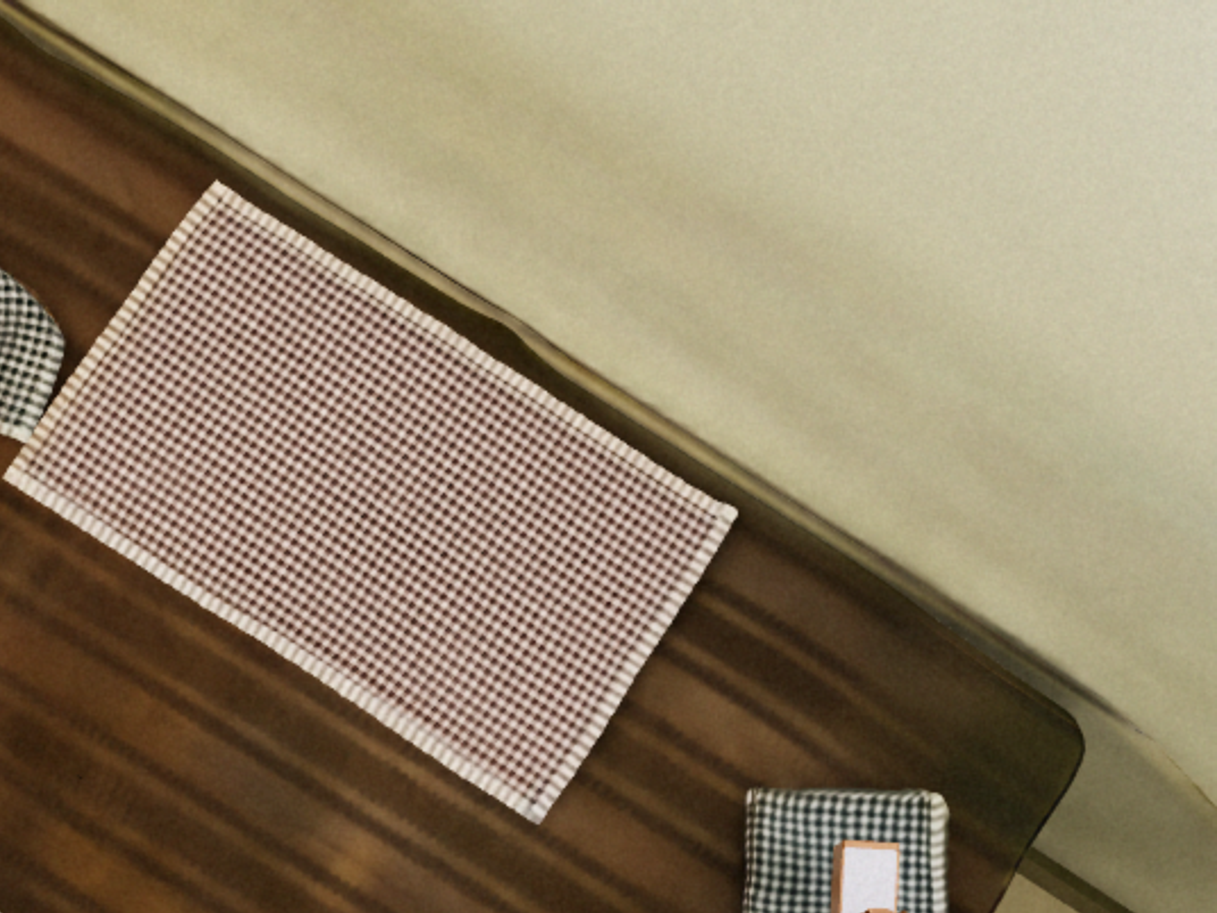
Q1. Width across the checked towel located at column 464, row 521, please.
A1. 0.30m.

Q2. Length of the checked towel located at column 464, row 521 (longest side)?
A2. 0.51m.

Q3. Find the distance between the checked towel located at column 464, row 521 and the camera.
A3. 4.50m.

